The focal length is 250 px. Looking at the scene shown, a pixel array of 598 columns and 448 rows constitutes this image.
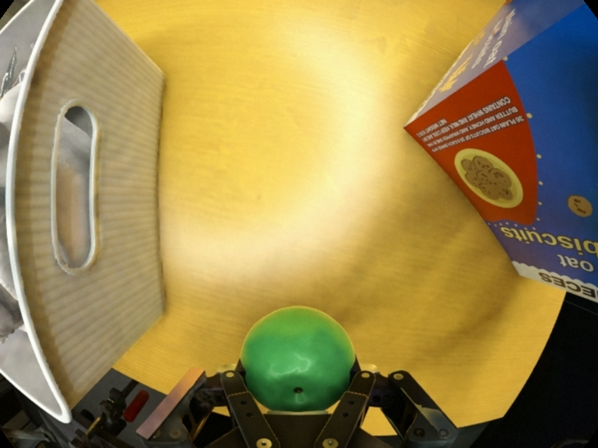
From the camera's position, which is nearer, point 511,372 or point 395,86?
point 395,86

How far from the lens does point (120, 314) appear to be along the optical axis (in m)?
0.147

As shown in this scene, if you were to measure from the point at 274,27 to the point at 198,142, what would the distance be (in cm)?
14.6

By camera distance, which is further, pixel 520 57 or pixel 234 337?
pixel 234 337

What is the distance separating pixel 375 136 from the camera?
21.3 cm

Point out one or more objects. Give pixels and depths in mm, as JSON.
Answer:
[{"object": "round green fruit", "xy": [297, 340], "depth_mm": 128}, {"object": "white plastic bin", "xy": [114, 75], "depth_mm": 125}]

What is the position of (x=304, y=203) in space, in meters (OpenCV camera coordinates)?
(0.004, -0.018, 0.218)

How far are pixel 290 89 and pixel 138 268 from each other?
21.0 centimetres

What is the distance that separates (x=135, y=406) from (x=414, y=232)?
0.500m

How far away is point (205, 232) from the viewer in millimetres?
221

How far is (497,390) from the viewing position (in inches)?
9.40

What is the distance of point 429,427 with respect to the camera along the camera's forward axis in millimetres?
73

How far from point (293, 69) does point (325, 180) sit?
0.374 feet

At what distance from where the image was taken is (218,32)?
8.01 inches

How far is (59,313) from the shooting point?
0.287 feet

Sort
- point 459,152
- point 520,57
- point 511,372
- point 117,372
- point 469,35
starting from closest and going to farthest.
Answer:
point 520,57 → point 459,152 → point 469,35 → point 511,372 → point 117,372

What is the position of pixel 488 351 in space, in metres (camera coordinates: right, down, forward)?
(0.250, 0.169, 0.232)

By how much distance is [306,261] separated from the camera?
0.223 meters
